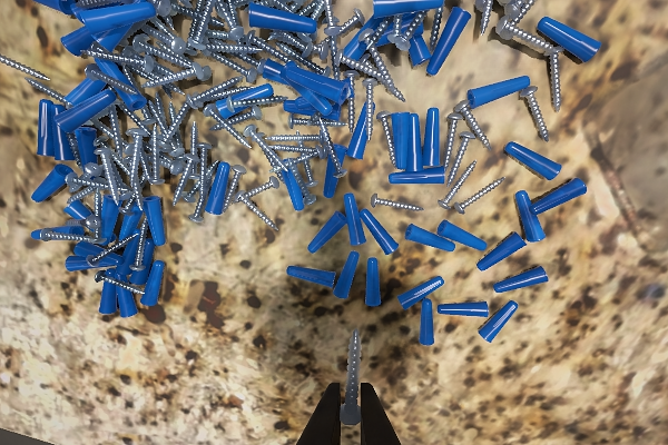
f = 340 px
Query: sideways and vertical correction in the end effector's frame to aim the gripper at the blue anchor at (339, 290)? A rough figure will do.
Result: Left by 1 centimeter and down by 2 centimeters
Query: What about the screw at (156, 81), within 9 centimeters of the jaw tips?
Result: No
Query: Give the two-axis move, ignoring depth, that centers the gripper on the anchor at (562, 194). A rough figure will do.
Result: Right by 11 centimeters and up by 4 centimeters
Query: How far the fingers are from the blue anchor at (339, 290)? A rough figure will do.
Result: 9 centimeters
